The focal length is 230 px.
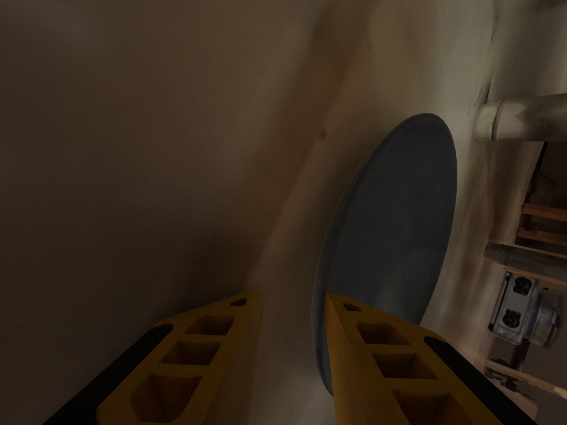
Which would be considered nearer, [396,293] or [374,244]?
[374,244]

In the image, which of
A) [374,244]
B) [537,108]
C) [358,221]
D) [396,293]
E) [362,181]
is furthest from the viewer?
[537,108]

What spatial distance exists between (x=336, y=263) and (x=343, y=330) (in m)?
0.065

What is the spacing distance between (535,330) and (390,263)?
1.754 m

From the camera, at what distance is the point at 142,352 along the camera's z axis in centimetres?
5.4

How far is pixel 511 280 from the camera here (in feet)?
4.397

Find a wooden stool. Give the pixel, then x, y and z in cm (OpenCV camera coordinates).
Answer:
[550, 214], at (120.2, 0.9, 105.0)

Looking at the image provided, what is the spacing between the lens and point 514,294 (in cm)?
131.2

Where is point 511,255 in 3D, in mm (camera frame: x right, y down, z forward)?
(497, 95, 508)

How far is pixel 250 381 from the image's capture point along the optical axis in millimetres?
74

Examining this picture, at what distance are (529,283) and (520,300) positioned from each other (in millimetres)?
106

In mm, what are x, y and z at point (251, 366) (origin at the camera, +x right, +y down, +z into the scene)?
(-10, 49, 75)

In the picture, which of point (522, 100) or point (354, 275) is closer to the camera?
point (354, 275)

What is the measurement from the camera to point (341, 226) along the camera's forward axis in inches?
3.51

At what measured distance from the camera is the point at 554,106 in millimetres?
212

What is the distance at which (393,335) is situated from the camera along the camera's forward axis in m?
0.066

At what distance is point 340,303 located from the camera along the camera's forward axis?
0.260 ft

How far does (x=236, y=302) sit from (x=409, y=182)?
0.149m
